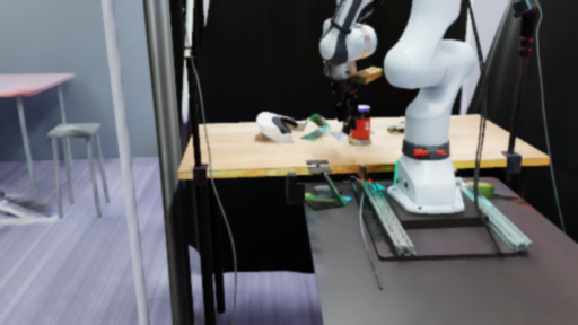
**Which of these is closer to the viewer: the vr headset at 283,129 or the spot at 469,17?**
vr headset at 283,129

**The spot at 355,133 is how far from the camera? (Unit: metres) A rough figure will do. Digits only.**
2.0

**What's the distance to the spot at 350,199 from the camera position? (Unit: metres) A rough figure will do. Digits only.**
1.5

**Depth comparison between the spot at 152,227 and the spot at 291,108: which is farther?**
spot at 152,227

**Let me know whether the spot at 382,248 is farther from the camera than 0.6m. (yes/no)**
yes

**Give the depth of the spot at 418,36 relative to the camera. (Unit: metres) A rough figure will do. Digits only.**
1.3

